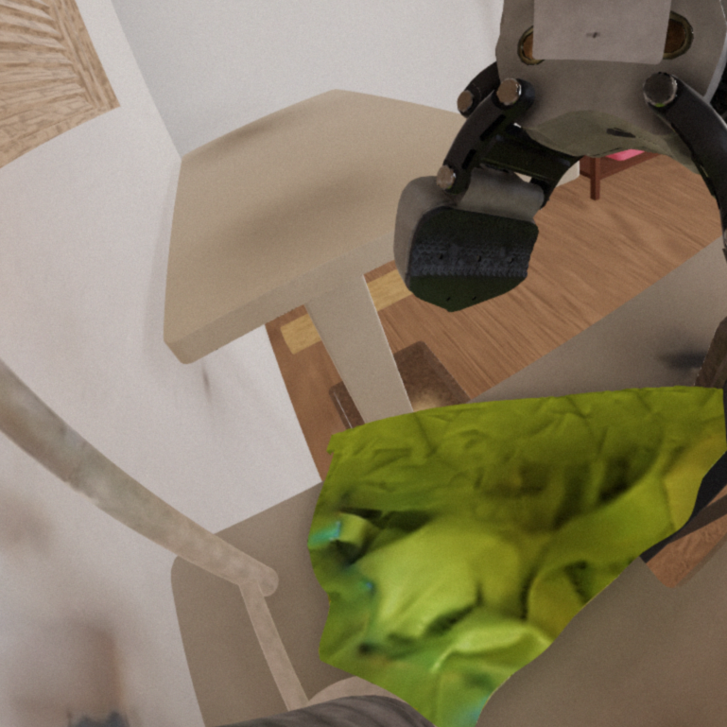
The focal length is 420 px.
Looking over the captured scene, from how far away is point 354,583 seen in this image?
163mm

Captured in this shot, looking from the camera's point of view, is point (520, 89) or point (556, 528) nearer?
point (520, 89)

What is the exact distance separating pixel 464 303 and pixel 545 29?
100mm

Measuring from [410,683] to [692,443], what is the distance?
14.8 cm

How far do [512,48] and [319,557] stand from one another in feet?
0.687

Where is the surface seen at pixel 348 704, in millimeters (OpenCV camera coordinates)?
(-7, 108, 104)

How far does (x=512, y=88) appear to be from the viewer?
87 mm

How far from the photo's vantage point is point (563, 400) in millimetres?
207

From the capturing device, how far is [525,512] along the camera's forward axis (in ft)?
0.559

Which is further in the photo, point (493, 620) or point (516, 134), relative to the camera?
point (493, 620)

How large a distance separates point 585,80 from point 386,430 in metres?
0.200

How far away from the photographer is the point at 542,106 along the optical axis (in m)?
0.088

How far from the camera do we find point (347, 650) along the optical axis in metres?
0.138

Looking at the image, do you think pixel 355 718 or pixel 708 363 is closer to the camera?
pixel 355 718

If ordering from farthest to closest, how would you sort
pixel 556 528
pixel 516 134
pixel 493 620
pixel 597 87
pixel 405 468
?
pixel 405 468 > pixel 556 528 > pixel 493 620 > pixel 516 134 > pixel 597 87

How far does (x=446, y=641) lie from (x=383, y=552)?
5.1cm

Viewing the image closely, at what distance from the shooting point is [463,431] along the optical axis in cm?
22.1

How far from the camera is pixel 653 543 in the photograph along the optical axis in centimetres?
12.4

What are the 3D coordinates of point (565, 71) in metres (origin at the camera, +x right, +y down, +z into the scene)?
(0.050, -0.072, 0.079)

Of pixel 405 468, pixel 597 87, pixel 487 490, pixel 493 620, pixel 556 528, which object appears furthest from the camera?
pixel 405 468

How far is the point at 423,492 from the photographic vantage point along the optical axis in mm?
196

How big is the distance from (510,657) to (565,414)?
12.8 centimetres

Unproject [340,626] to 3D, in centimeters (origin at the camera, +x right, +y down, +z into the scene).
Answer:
(-1.1, 10.6, 14.8)
